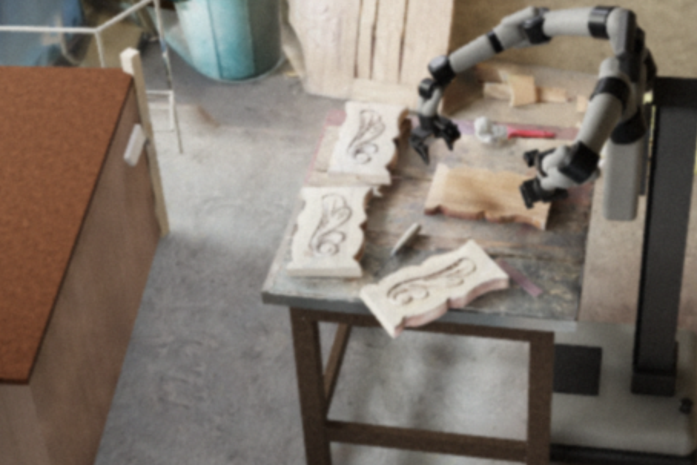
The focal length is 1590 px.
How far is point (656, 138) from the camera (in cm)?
403.2
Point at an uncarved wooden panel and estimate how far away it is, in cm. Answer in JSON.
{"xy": [462, 198], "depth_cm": 429.6}
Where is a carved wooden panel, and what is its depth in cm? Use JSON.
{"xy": [372, 137], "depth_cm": 446.1}
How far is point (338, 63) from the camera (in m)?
6.030
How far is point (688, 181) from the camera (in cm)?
409.5
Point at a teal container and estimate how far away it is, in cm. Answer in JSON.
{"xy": [232, 39], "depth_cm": 602.3}
